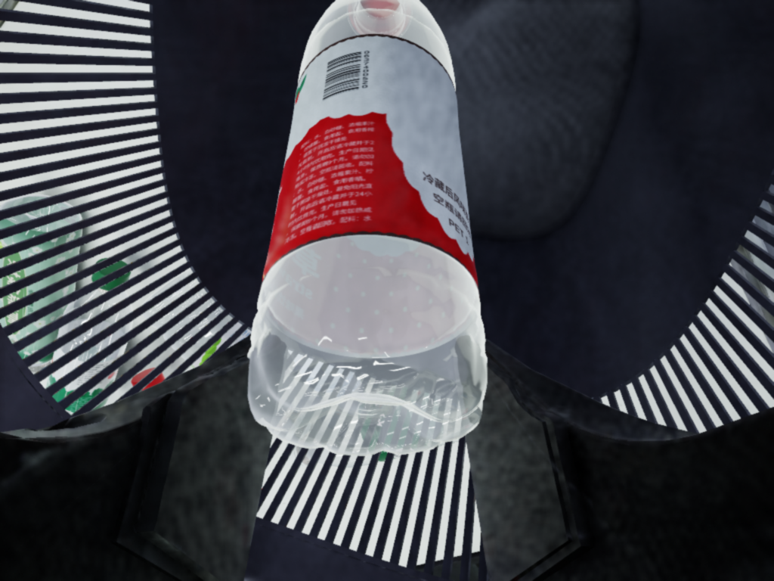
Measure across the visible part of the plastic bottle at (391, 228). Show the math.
Real size ≈ 5.5 cm
Edges: (273, 228), (469, 228)
Apparent size = 469 - 273 = 196 px
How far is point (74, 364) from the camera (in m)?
0.49
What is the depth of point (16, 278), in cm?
46.0
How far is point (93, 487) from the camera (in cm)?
6.2
